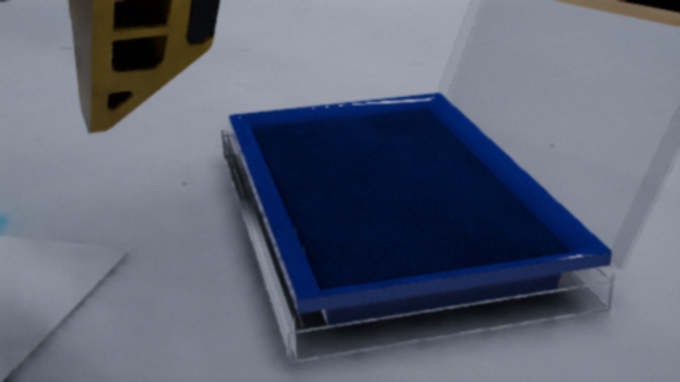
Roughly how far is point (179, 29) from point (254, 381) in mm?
85

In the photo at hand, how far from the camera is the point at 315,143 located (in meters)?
0.304

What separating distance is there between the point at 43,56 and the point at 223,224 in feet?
0.756

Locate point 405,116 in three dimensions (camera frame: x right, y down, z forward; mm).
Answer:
(25, -28, 326)

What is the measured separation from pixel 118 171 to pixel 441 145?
12.0cm

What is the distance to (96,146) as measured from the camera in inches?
13.71

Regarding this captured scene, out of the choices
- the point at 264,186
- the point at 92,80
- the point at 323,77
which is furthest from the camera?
the point at 323,77

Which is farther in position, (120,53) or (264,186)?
(264,186)

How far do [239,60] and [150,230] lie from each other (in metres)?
0.186

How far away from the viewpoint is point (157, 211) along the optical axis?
0.294 m

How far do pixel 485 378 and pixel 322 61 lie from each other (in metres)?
0.264

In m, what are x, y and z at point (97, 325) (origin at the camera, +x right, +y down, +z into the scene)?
(-0.064, 0.036, 0.233)

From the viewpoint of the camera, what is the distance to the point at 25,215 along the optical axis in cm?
29.3

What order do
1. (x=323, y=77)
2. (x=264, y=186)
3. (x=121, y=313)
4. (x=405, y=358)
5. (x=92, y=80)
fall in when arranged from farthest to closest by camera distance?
(x=323, y=77), (x=264, y=186), (x=121, y=313), (x=405, y=358), (x=92, y=80)

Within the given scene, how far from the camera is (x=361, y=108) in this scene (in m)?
0.332

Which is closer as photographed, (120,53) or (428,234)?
(120,53)

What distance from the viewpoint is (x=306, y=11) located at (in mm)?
537

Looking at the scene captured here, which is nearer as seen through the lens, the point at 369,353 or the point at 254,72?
the point at 369,353

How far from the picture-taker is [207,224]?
285 mm

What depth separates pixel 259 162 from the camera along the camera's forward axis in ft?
0.944

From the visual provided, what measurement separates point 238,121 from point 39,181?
0.249 ft

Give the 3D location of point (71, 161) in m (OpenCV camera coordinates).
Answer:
(-0.103, -0.011, 0.335)

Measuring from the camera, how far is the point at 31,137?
35.9 cm
